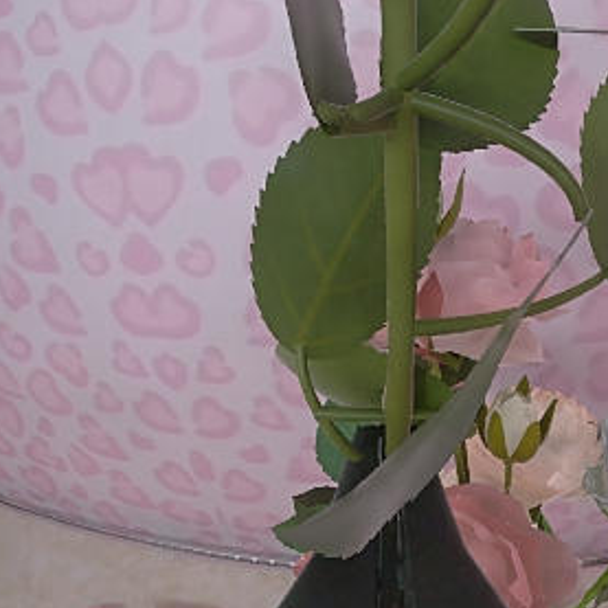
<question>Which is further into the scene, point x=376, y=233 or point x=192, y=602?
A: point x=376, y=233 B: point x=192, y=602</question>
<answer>B</answer>
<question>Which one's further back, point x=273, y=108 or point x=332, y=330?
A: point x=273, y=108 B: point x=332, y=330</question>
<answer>A</answer>
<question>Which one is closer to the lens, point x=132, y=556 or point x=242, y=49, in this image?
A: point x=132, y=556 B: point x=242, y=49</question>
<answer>B</answer>
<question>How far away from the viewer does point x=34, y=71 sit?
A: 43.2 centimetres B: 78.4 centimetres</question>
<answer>A</answer>
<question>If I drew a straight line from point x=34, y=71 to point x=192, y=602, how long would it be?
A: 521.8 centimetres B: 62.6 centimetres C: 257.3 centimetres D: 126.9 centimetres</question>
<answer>B</answer>
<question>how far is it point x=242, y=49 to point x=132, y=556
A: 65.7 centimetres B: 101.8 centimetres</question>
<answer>A</answer>
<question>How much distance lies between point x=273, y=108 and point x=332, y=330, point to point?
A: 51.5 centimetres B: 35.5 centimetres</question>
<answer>B</answer>
